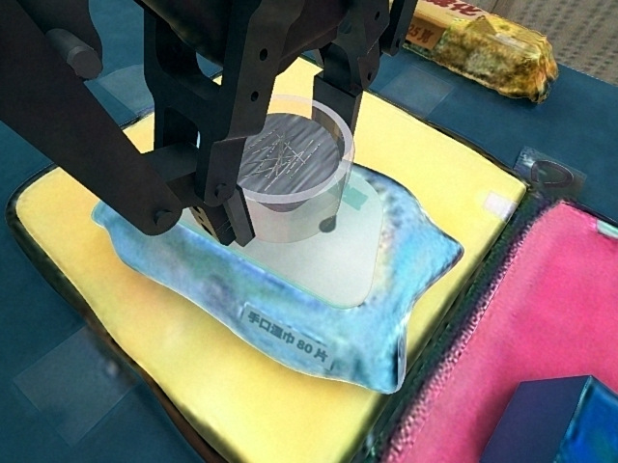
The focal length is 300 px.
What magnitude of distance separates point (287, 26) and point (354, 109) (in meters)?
0.071

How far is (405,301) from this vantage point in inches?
6.08

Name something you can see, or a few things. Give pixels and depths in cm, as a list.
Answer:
- yellow biscuit pack [464,29]: 28.9 cm

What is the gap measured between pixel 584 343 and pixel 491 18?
30.2cm

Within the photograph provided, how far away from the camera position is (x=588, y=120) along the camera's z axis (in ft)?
0.949

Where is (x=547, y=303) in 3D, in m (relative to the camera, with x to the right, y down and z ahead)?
(0.153, 0.046, 0.195)

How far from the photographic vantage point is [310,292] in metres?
0.135

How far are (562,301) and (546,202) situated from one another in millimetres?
81

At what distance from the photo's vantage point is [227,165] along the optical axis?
0.086m

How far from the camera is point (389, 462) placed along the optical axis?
0.495ft

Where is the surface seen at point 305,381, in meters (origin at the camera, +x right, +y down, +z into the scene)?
(-0.002, 0.083, 0.168)

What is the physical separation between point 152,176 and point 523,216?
0.253 m

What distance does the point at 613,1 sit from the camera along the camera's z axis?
596mm

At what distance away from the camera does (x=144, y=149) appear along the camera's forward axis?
0.820ft

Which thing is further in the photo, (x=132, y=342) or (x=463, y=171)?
(x=463, y=171)

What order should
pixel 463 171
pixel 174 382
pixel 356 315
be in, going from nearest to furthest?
pixel 356 315 < pixel 174 382 < pixel 463 171

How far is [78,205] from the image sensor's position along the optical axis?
0.221 metres

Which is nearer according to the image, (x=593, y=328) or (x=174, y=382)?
(x=174, y=382)
